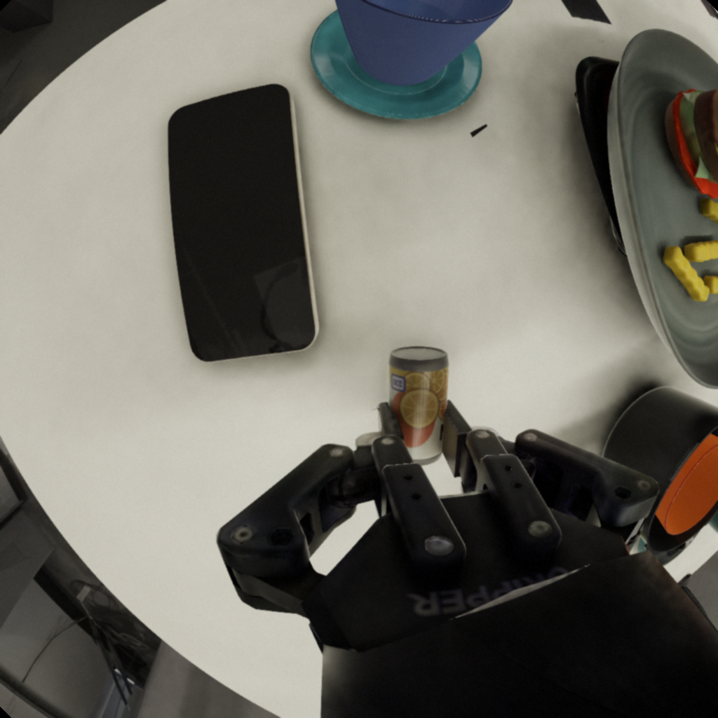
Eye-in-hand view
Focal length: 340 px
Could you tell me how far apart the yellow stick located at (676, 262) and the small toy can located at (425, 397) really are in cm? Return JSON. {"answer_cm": 17.6}
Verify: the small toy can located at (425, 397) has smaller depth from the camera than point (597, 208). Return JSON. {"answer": true}
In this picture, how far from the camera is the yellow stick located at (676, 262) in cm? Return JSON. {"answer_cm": 13.6}
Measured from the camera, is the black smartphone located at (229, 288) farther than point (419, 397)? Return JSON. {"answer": true}
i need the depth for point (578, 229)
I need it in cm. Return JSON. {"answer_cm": 17.9}
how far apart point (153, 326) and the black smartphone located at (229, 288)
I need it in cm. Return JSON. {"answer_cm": 6.4}
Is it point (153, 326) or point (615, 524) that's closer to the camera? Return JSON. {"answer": "point (615, 524)"}
